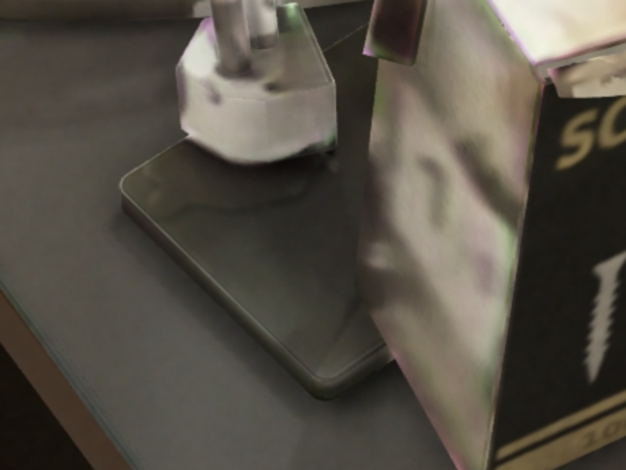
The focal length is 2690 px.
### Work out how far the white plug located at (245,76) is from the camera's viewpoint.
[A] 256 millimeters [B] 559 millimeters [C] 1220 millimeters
[B]

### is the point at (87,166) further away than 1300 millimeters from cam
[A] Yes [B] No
[B]

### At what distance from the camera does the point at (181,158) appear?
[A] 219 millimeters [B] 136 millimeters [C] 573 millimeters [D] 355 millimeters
[C]

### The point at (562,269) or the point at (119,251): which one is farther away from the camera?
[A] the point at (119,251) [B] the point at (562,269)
[A]

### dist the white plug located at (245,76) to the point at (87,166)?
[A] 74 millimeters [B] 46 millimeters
[B]

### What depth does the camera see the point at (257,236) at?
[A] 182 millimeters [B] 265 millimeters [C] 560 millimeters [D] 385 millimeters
[C]

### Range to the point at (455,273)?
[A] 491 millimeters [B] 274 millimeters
[A]

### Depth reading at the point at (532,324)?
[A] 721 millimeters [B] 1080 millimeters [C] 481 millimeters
[C]

